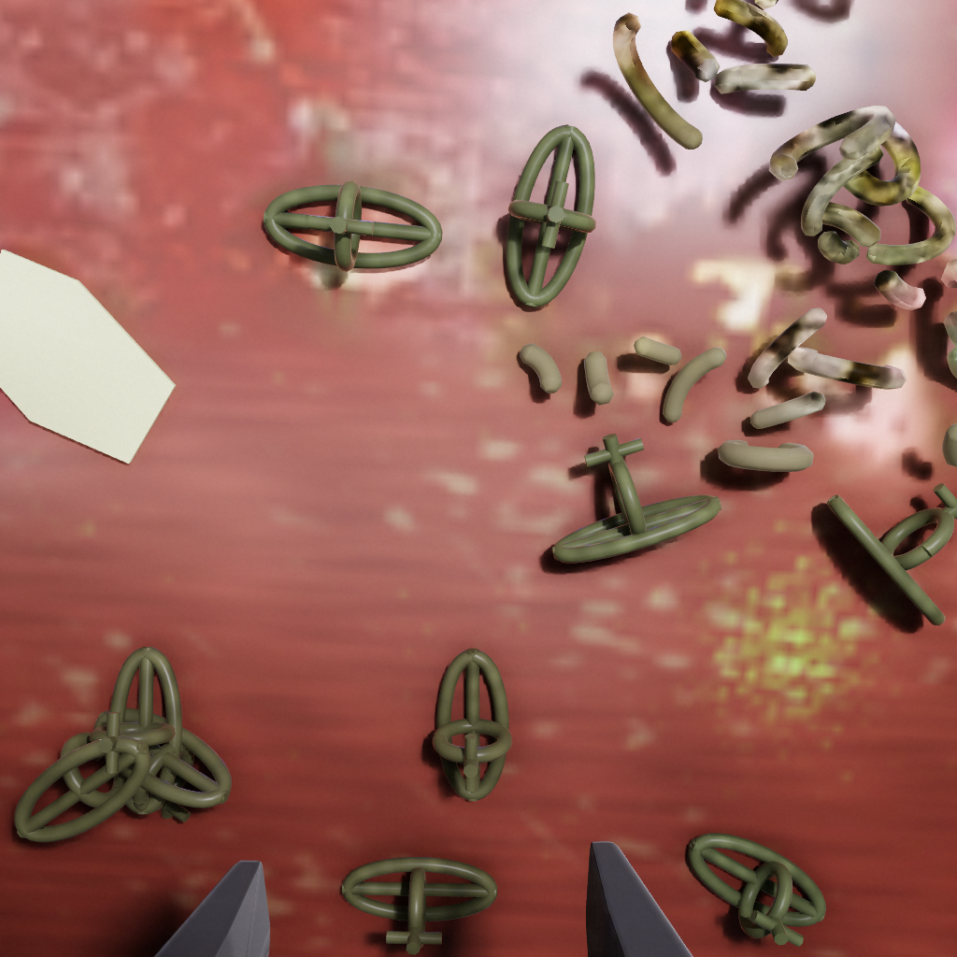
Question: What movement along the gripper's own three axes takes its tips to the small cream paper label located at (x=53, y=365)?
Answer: 2.7 inches left / 1.7 inches up / 3.0 inches forward.

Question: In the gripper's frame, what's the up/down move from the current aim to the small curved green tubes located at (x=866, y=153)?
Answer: 3.2 inches up.

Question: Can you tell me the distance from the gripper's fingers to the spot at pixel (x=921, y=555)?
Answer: 3.9 inches.

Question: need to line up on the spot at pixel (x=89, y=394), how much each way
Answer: 2.4 inches left / 1.5 inches up.

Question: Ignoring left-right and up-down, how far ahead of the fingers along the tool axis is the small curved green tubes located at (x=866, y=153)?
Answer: 2.3 inches.

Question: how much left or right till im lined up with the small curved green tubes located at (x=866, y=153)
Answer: 2.5 inches right.

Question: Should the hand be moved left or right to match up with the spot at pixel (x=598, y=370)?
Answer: Right.

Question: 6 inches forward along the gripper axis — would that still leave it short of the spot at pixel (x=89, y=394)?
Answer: Nope.

